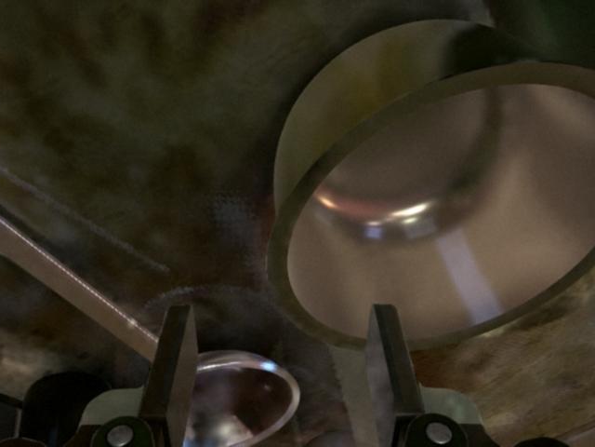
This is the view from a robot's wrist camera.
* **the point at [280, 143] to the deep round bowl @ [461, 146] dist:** 8.7 centimetres.
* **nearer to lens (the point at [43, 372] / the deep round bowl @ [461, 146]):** The deep round bowl @ [461, 146].
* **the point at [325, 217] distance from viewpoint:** 24.0 centimetres.
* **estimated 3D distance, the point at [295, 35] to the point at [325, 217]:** 7.8 centimetres.
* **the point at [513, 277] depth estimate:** 22.4 centimetres.
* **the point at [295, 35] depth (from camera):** 19.0 centimetres.
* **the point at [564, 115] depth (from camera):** 20.1 centimetres.
